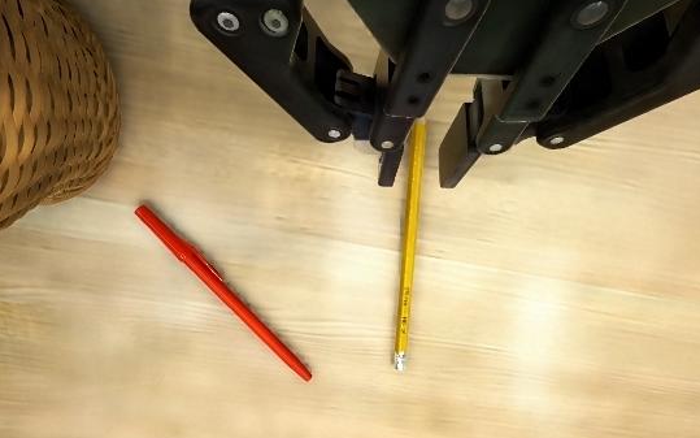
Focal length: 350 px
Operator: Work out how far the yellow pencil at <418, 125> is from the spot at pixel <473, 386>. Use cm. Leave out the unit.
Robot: 18.0
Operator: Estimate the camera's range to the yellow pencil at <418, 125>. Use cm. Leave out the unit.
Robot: 19.4
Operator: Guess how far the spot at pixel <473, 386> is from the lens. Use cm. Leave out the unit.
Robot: 23.7
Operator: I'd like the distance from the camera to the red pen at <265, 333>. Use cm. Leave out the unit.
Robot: 22.3
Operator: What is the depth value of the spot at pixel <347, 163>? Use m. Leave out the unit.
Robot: 0.206
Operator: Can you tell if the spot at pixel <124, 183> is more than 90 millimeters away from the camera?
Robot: Yes
